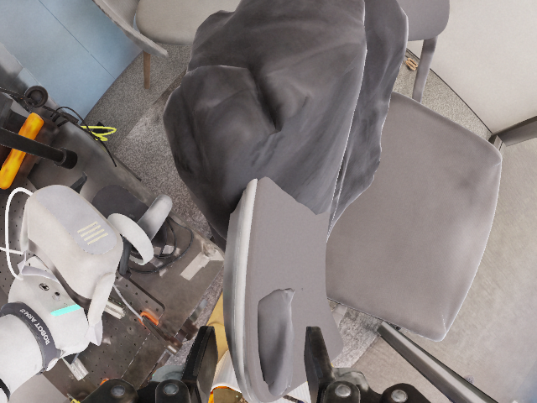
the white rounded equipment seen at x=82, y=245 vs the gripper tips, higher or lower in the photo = higher
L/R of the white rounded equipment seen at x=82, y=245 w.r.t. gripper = left
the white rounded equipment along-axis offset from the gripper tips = 158 mm
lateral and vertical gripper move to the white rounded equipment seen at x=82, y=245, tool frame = left by 220 mm, down by 18 mm
